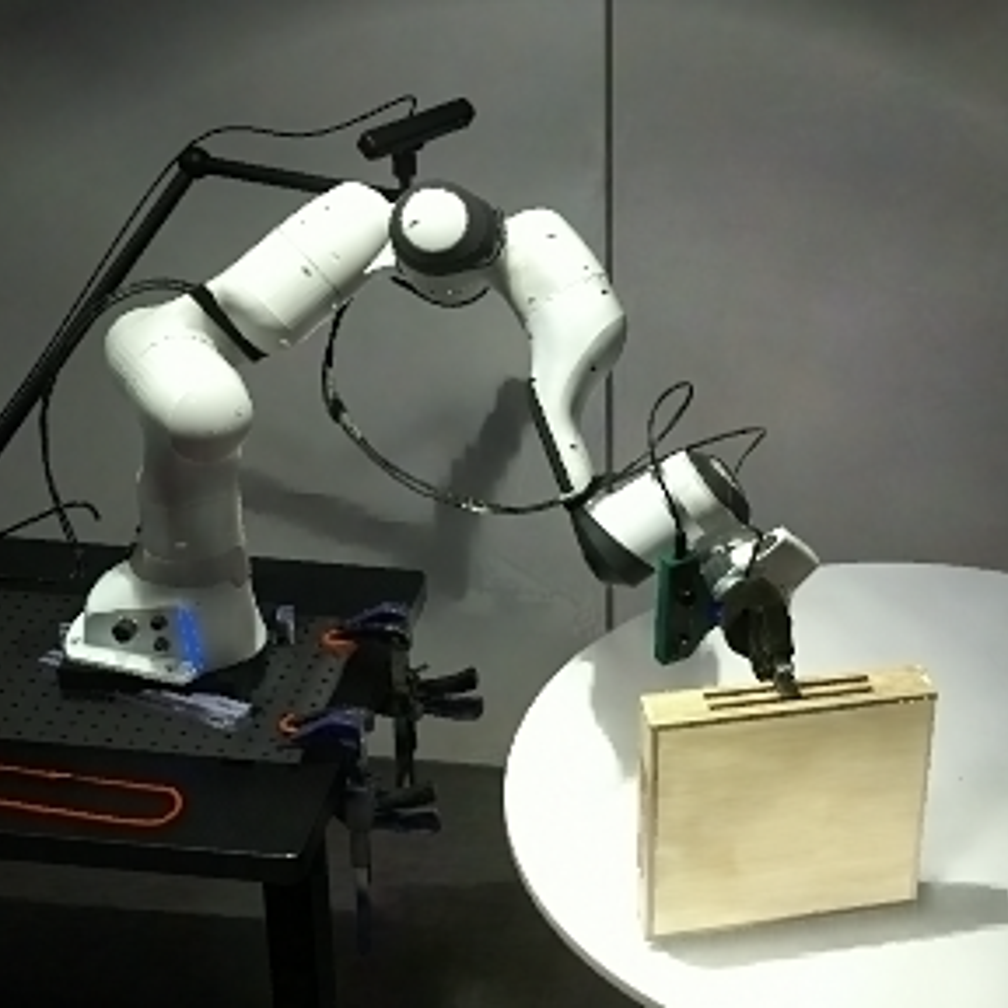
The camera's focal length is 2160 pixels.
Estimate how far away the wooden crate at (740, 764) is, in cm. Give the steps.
Actual size ≈ 30.8 cm
Edge pixels: (637, 819), (926, 786)
Size in the image = sqrt((926 - 637)^2 + (819 - 786)^2) = 291 px
Distance = focal length * actual size / size in the image = 2160 * 30.8 / 291 = 228.6 cm
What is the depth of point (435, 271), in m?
2.32
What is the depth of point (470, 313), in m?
3.35
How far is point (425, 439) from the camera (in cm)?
346.6
